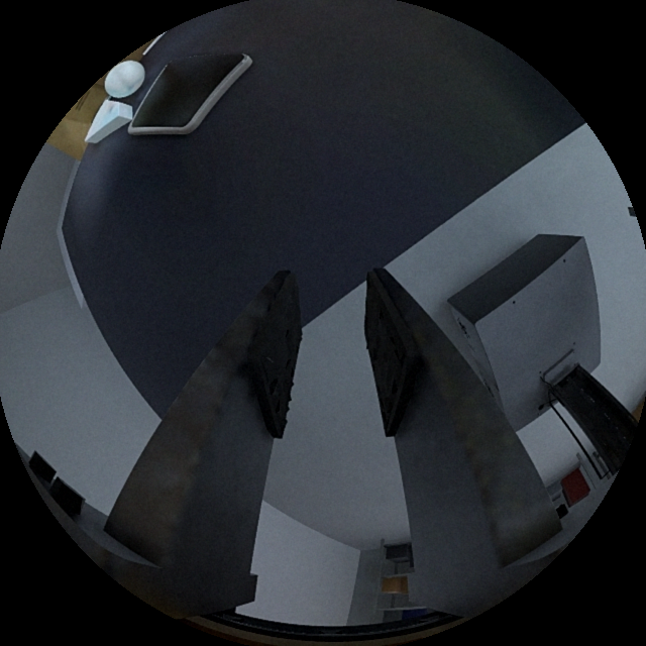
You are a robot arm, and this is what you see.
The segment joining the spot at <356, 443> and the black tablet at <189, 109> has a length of 1441 millimetres.
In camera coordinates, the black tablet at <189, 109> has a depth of 120 millimetres.
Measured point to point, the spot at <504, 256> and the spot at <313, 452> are 1493 millimetres apart.
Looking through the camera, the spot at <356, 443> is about 1194 millimetres away.
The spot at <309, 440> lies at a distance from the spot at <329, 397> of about 389 millimetres.
